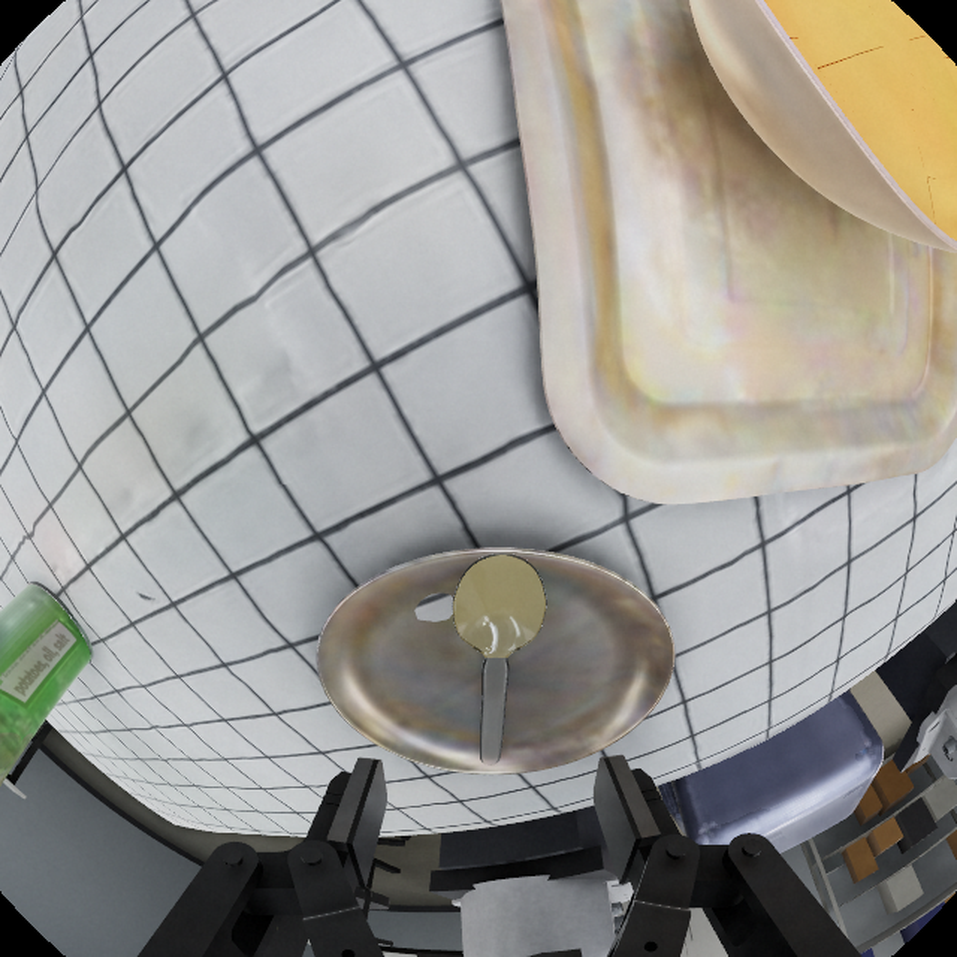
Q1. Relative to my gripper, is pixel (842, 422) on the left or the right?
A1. Right

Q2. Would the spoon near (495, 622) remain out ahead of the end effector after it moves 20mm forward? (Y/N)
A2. Y

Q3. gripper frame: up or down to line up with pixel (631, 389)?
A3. Up

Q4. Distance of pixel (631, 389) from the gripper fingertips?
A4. 125mm

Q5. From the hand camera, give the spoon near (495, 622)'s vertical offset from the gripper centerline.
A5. Up 40mm

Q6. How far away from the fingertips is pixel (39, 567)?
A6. 273mm

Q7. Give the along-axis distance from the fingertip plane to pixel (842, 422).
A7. 6mm

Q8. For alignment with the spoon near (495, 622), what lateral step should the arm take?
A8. Right 2mm

